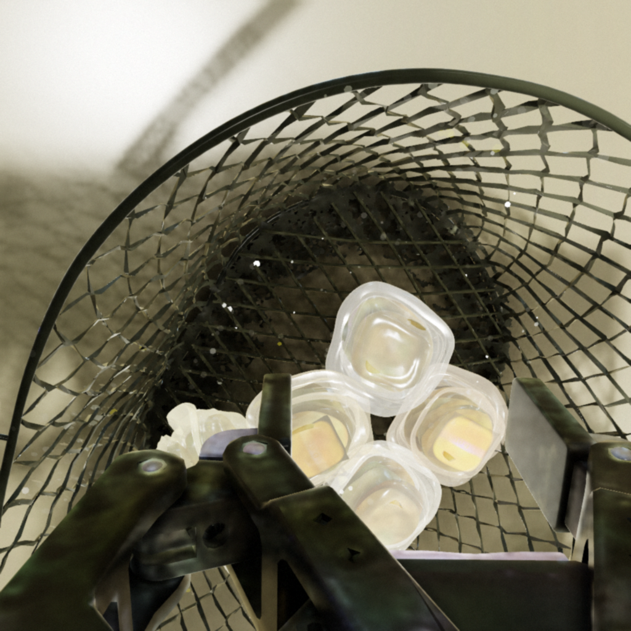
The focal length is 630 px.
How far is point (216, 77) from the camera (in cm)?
21.3
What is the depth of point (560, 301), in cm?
19.9
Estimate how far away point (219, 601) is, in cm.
25.9
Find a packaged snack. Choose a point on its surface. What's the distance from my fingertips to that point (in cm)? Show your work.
Where the fingertips would meet: pixel (397, 402), depth ≈ 17.3 cm
Packaged snack: pixel (384, 374), depth ≈ 20.6 cm
Forward = object depth − fingertip depth = 20.6 − 17.3 = 3.3 cm
Right of the fingertips ≈ 0.0 cm
Down from the fingertips ≈ -0.5 cm
Distance = √(forward² + right² + down²) = √(3.3² + 0.0² + (-0.5)²) = 3.3 cm
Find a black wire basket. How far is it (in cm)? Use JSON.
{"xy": [305, 95], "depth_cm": 11.5}
